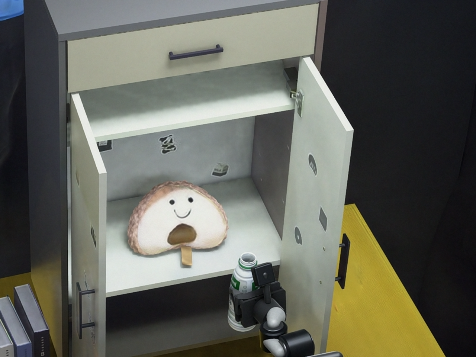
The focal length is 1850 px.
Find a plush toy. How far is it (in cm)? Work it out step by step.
Position in the image: (170, 201)
Edges: (133, 209), (226, 233)
Size in the image = sqrt((226 - 133)^2 + (233 - 209)^2) = 96 px
Physical size: about 21.2 cm
Distance from the camera = focal length * physical size / size in the image = 1850 * 21.2 / 96 = 408.5 cm
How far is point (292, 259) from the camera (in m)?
4.023
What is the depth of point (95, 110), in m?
3.776
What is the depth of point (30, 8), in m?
3.726
